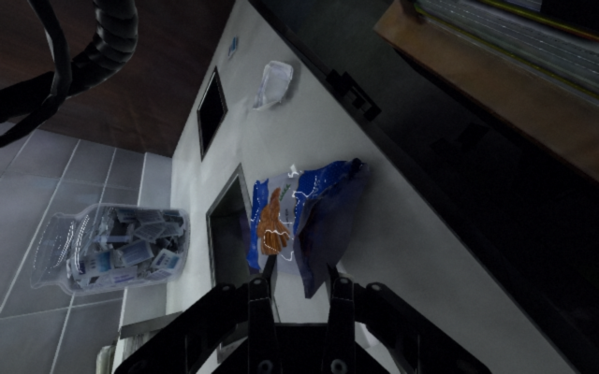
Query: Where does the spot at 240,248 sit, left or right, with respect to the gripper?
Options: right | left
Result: left
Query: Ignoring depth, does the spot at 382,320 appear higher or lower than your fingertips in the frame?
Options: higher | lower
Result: lower
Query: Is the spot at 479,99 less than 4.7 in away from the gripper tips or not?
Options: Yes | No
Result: No
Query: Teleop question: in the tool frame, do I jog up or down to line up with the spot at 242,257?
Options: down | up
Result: down
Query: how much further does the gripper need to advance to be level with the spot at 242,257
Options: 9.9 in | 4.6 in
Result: 9.9 in
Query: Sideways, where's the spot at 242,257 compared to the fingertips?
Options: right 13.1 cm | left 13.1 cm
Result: left 13.1 cm
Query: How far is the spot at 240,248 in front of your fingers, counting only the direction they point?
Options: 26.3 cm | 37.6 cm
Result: 26.3 cm
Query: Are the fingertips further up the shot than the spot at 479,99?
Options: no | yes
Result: no
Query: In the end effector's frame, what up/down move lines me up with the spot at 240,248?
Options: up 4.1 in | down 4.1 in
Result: down 4.1 in
